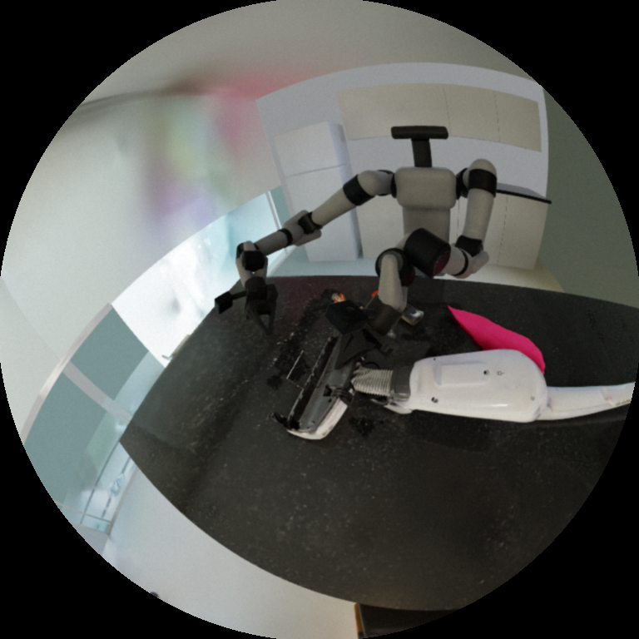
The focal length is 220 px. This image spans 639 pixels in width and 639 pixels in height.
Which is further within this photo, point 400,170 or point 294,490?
point 400,170

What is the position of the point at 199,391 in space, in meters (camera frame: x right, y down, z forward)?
(-0.327, 0.196, 0.521)

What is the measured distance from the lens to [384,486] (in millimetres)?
285

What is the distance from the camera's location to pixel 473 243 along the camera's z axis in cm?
43.7

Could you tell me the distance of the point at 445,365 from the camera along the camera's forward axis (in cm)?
31.2

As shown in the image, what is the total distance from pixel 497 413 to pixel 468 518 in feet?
0.618

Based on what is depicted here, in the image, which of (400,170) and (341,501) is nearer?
(341,501)

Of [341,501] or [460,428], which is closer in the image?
[341,501]

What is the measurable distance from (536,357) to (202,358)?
0.909 meters

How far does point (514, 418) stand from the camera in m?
0.215

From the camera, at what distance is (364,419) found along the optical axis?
388mm

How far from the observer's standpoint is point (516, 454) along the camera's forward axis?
0.235 metres

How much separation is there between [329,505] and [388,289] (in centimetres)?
36.6

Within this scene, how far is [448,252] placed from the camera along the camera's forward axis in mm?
286

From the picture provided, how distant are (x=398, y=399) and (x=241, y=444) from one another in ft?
1.068

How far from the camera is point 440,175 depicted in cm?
49.1

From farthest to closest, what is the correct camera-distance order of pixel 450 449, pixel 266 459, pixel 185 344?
1. pixel 185 344
2. pixel 266 459
3. pixel 450 449

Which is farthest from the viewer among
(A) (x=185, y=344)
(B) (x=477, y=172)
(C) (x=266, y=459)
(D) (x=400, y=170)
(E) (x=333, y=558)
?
(A) (x=185, y=344)

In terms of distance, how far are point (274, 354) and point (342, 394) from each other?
26.5cm

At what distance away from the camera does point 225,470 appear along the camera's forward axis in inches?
13.85

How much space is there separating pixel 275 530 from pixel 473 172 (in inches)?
36.39

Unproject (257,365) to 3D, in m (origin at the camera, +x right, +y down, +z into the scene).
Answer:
(-0.160, 0.119, 0.550)

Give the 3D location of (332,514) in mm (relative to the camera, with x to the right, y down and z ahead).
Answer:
(21, 321, 266)
